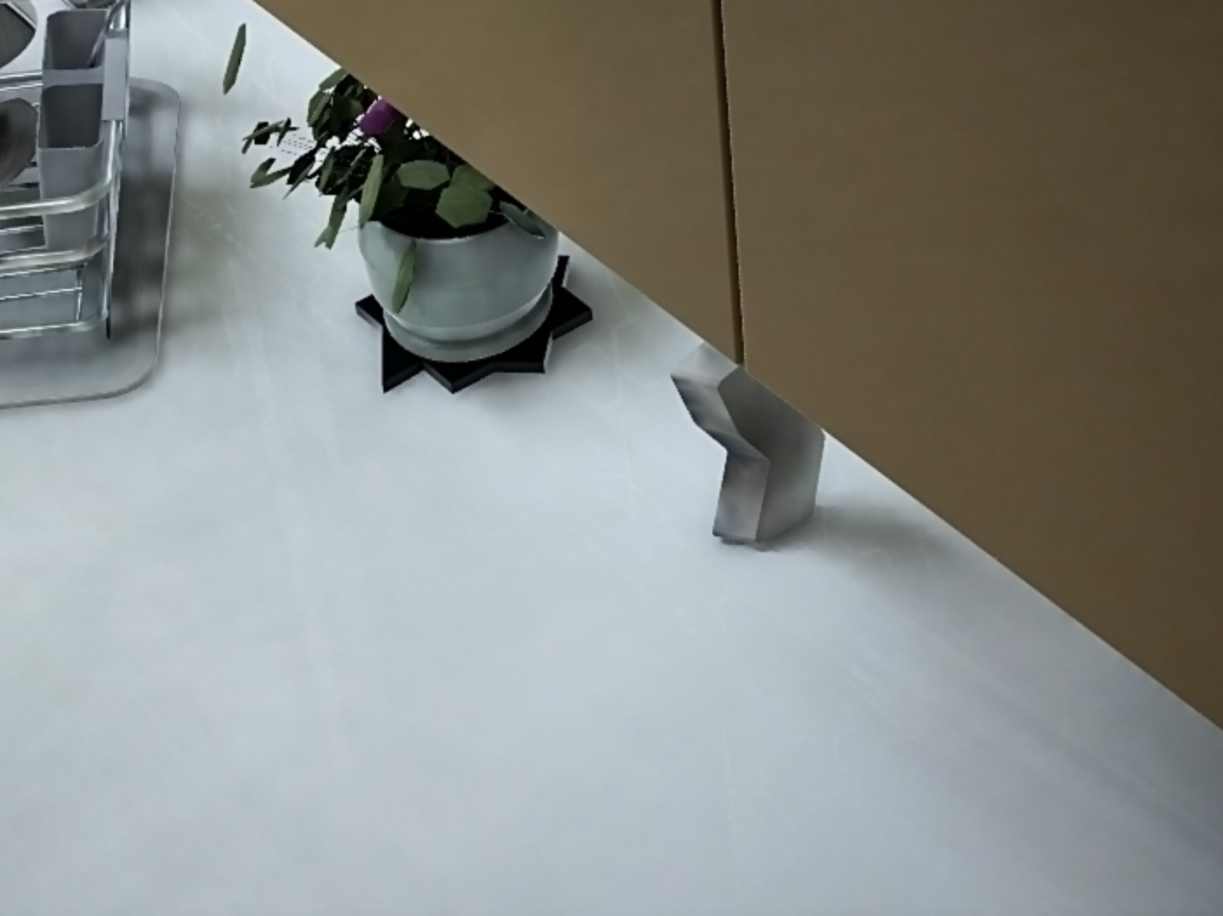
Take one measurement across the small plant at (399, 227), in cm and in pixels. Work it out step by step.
Real size ≈ 17.5 cm
Endpoints: (303, 155), (536, 330)
Apparent size = √((536 - 303)² + (330 - 155)²) = 291 px
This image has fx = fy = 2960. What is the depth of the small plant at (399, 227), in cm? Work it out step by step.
Depth = focal length × real size / apparent size = 2960 × 17.5 / 291 = 178.0 cm
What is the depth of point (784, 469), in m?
1.650
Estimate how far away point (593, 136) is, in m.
1.096
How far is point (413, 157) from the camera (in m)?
1.753
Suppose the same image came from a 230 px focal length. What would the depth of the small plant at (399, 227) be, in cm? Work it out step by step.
Depth = focal length × real size / apparent size = 230 × 17.5 / 291 = 13.8 cm
